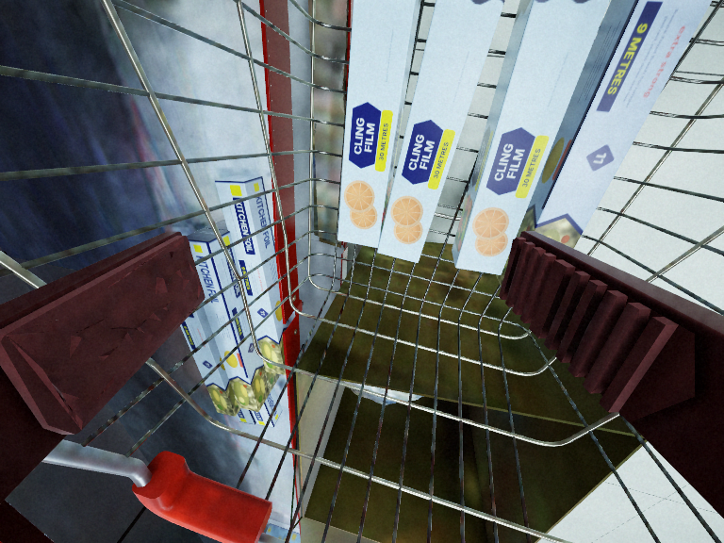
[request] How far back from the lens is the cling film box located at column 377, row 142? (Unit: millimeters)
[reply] About 218 mm.
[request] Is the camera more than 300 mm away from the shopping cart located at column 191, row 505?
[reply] No.
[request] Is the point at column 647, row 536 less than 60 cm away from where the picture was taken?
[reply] No.
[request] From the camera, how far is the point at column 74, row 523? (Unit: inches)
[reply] About 28.2 in.
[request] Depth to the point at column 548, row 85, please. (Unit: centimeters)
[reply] About 17.9 cm.
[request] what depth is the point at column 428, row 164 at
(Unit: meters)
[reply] About 0.218 m.
